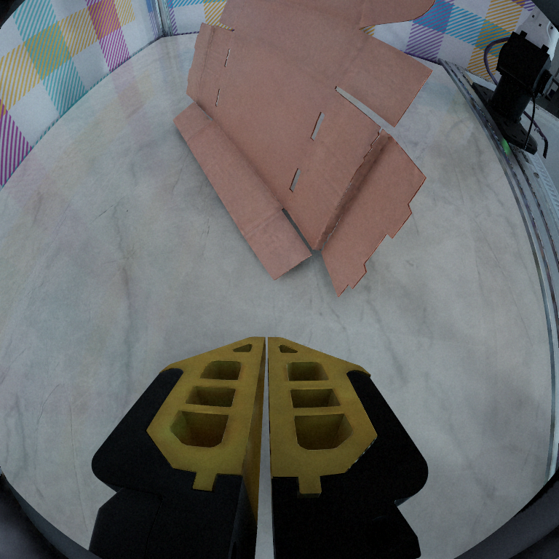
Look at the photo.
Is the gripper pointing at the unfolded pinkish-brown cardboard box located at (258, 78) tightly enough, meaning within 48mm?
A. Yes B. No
B
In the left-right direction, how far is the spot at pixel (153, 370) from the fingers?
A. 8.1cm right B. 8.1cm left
B
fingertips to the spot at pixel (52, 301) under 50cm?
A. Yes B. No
A
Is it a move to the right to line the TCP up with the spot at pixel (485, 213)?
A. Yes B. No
A
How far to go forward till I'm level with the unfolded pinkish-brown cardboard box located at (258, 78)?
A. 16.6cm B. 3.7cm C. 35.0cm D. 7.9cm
A
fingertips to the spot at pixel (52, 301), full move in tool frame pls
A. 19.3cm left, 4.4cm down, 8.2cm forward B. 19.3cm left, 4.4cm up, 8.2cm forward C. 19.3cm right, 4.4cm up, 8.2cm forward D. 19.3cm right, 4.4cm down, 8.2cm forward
A
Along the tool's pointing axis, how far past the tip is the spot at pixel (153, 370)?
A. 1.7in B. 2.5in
A
